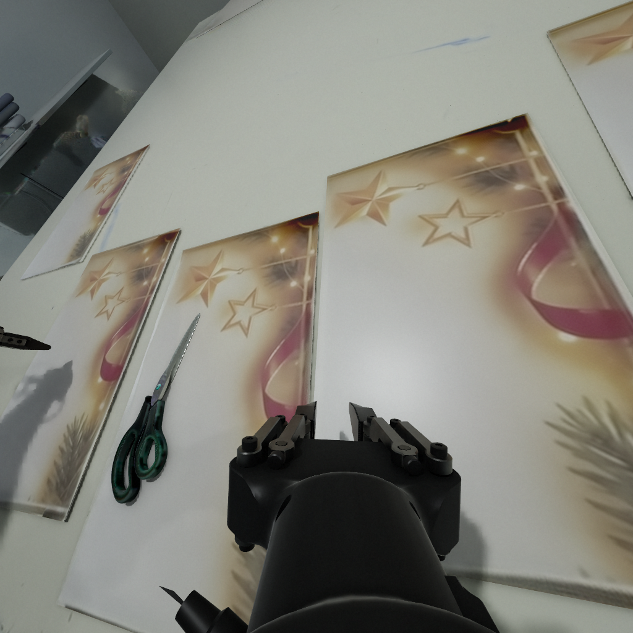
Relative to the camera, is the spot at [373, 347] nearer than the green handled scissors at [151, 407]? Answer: yes
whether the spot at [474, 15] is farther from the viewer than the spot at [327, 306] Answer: yes
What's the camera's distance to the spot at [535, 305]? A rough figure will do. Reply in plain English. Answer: 25 cm, roughly.
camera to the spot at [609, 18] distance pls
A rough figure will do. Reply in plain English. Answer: Maybe 38 cm.
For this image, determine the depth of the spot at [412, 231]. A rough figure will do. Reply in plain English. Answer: It's 34 cm away.
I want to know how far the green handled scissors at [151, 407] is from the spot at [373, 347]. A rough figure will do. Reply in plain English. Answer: It comes to 29 cm.
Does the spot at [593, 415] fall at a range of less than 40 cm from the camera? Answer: yes
